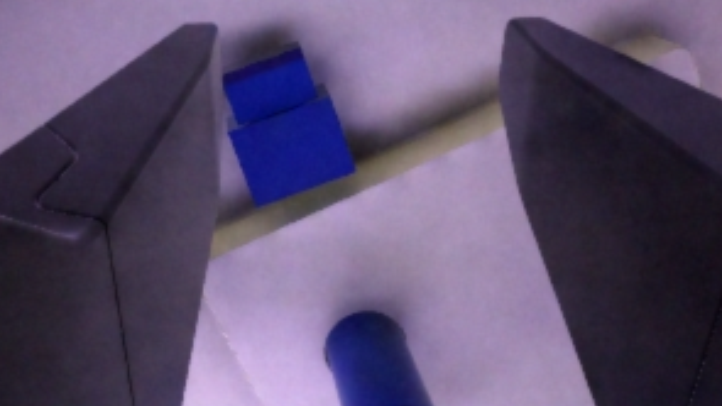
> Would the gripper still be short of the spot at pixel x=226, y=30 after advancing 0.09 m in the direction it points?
no
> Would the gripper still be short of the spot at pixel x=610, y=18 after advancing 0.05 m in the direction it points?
yes
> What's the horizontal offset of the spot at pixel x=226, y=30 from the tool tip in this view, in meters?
0.02 m left, roughly.
